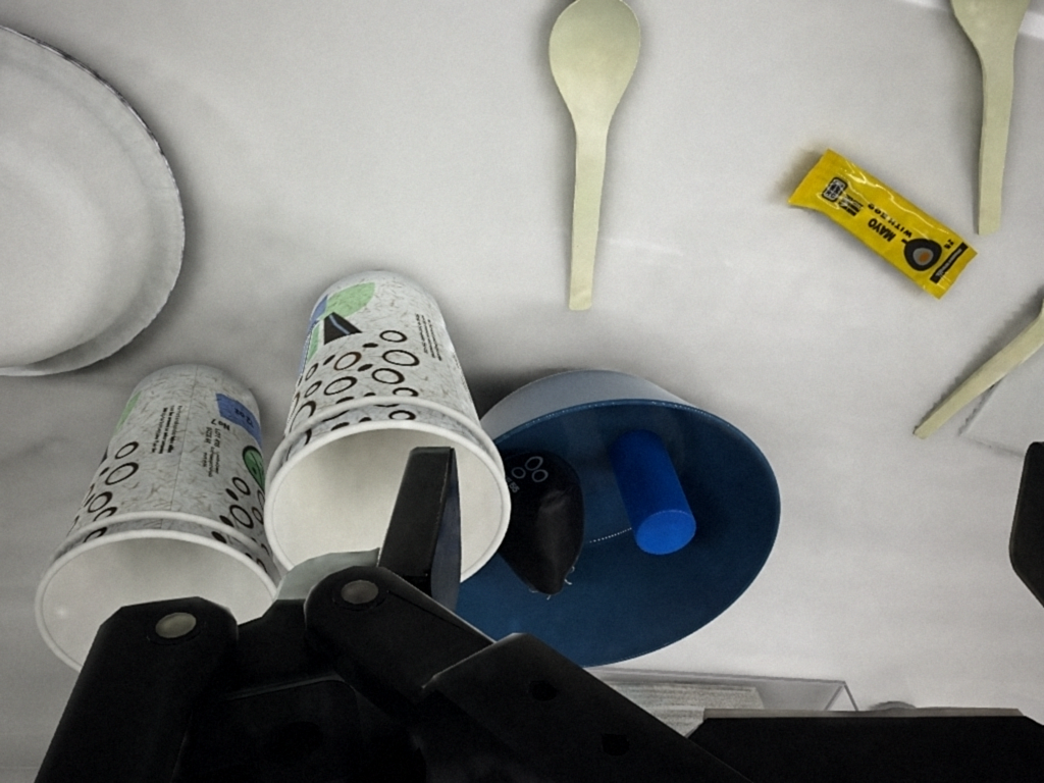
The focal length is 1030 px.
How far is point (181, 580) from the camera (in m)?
0.46
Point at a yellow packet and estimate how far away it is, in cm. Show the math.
Pixel: (837, 183)
Edge pixels: (869, 247), (902, 196)
Size in the image = sqrt((902 - 869)^2 + (247 - 196)^2) = 61 px
True size ≈ 2.7 cm
Depth = focal length * true size / size in the image = 1030 * 2.7 / 61 = 45.6 cm
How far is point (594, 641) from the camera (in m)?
0.55
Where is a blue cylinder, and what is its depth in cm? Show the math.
Pixel: (647, 461)
Edge pixels: (626, 432), (673, 551)
Size in the image = sqrt((673 - 626)^2 + (551 - 432)^2) = 128 px
True size ≈ 6.7 cm
Depth = focal length * true size / size in the image = 1030 * 6.7 / 128 = 53.9 cm
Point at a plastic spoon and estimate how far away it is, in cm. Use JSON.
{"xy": [596, 52], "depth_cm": 41.3}
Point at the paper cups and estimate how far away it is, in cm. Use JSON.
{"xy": [160, 445], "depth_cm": 41.6}
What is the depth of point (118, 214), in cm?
39.3
